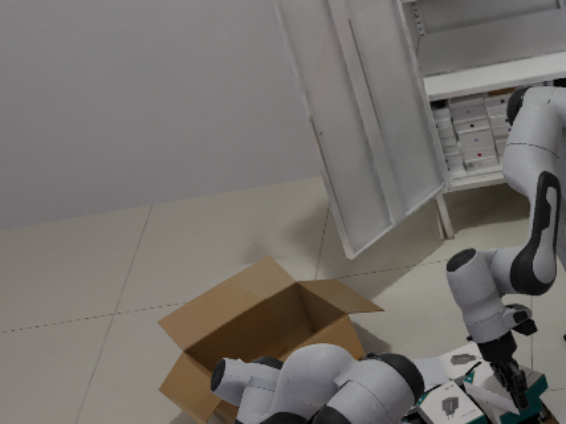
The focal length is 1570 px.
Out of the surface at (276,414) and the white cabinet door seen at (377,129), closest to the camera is the surface at (276,414).
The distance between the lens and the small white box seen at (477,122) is 4.2 m.
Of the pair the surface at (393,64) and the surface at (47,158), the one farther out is the surface at (47,158).
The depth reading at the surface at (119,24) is 4.6 m.
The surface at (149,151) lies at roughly 4.9 m from the camera.
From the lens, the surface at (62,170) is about 4.9 m away.
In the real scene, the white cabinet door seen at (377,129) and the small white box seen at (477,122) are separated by 0.3 m, point to point.
